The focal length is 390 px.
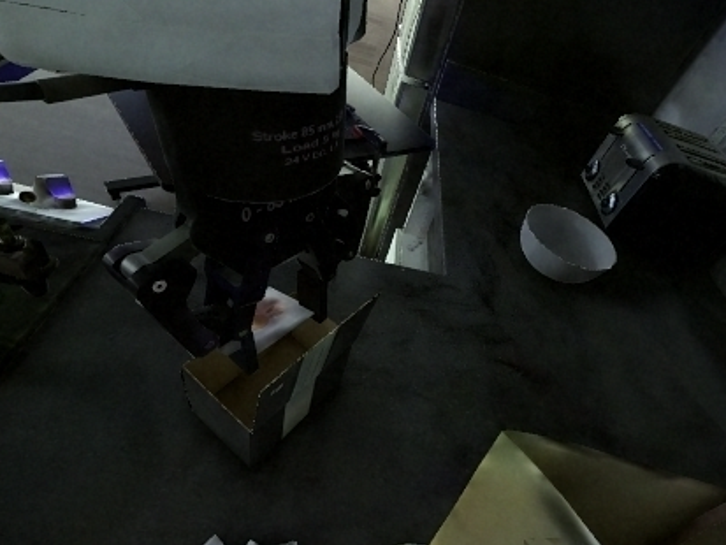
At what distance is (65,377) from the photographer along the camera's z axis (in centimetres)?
40.6

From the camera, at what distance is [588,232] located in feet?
2.303

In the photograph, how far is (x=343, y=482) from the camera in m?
0.381

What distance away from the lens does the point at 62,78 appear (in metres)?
0.120

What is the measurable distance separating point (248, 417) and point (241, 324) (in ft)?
0.777

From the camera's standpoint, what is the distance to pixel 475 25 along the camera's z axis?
3.282 feet

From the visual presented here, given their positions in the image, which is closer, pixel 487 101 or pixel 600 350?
pixel 600 350

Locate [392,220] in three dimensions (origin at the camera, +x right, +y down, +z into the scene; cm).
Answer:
(12.6, -19.1, 147.5)

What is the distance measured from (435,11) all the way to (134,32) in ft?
3.707

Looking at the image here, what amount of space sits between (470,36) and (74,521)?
3.892 feet

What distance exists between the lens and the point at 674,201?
27.58 inches

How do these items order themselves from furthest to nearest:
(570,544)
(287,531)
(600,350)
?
(600,350) → (287,531) → (570,544)

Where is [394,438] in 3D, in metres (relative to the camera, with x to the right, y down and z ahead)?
(0.038, 0.183, 0.420)

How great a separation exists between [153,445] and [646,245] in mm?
920

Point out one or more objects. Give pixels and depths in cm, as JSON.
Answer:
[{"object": "toaster", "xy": [658, 213], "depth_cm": 72.4}, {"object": "bowl", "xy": [575, 252], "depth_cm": 71.4}]

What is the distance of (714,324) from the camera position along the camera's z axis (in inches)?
26.55

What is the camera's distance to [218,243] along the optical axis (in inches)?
6.82

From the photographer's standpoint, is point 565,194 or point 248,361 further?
point 565,194
